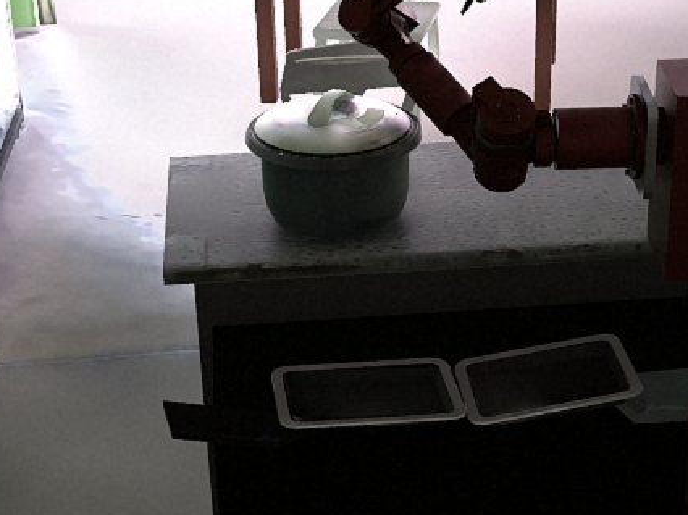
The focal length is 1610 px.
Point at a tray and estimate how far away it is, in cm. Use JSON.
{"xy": [398, 401], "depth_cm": 298.4}
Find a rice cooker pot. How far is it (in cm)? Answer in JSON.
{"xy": [356, 184], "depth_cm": 274.3}
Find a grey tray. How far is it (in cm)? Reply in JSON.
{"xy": [449, 386], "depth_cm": 297.6}
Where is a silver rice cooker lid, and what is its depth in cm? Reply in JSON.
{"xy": [294, 125], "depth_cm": 276.9}
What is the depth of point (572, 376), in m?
3.028
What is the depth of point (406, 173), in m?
2.829
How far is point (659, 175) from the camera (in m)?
2.465
